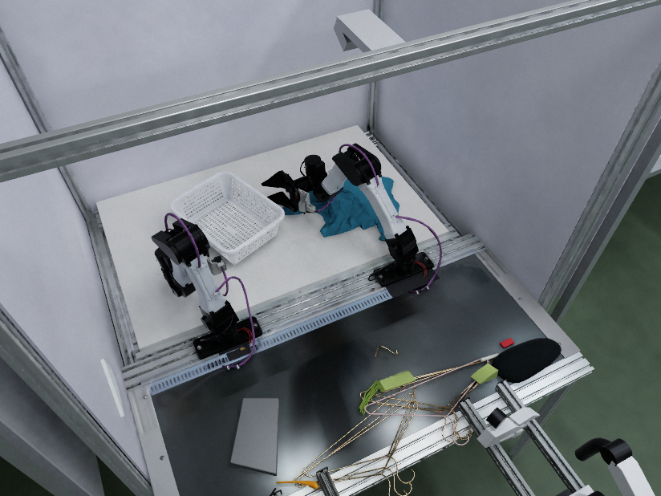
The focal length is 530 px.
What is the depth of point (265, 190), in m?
2.016
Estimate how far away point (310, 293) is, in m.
1.743
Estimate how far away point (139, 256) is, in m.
1.804
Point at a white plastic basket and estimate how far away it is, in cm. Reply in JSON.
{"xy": [174, 205], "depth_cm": 181.8}
